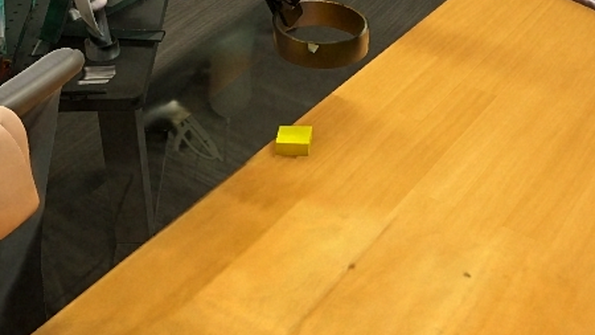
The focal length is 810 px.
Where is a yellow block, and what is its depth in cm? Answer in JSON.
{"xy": [290, 134], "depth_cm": 72.9}
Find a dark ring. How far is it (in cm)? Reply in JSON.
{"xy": [343, 48], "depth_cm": 69.5}
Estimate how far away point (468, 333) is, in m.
0.568
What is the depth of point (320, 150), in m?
0.736
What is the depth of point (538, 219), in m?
0.670
